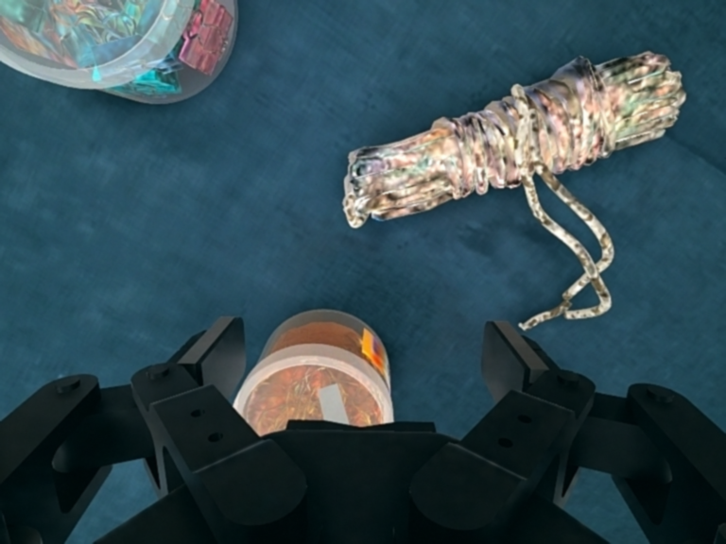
Q: distance camera the coiled rope at (373, 183)
[millimetres] Answer in JSON.
A: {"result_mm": 199}
Q: Estimate depth: the spot at pixel (457, 125). [millimetres] Answer in JSON.
A: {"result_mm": 198}
Q: Quick one: depth of the spot at pixel (57, 464)? [millimetres] Answer in JSON.
A: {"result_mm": 95}
Q: which of the spot at pixel (508, 510) and the spot at pixel (631, 76) does the camera see from farther away
Answer in JSON.
A: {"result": "spot at pixel (631, 76)"}
Q: Say how far the spot at pixel (496, 446) is from the coiled rope at (373, 183). [millimetres] Answer in JSON.
A: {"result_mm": 149}
Q: Between the spot at pixel (613, 407) and the spot at pixel (496, 446), which is further from where the shot was taken? Answer in JSON.
A: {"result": "spot at pixel (613, 407)"}
Q: Depth of the spot at pixel (169, 364) from the viewer? [millimetres] Answer in JSON.
A: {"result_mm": 106}
